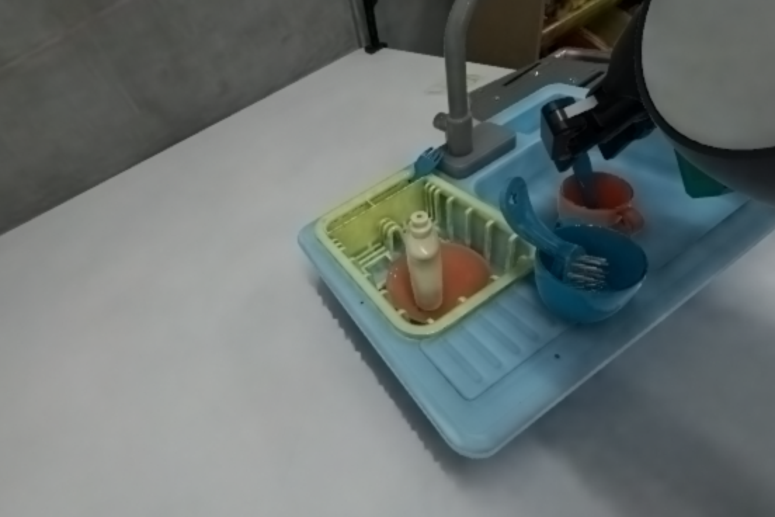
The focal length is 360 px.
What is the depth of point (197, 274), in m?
0.547
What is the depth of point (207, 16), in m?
0.836
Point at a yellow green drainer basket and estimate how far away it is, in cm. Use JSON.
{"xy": [369, 224], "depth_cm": 37.9}
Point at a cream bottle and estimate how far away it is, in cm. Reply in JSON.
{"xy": [426, 267], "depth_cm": 29.6}
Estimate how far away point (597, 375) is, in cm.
30.8
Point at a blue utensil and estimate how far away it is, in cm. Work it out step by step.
Location: (525, 226)
Edge pixels: (501, 190), (601, 289)
Size in pixels = √((601 - 501)² + (289 - 190)²) = 141 px
Actual size ≈ 9.1 cm
Depth = focal length · actual size / size in pixels = 360 · 9.1 / 141 = 23.2 cm
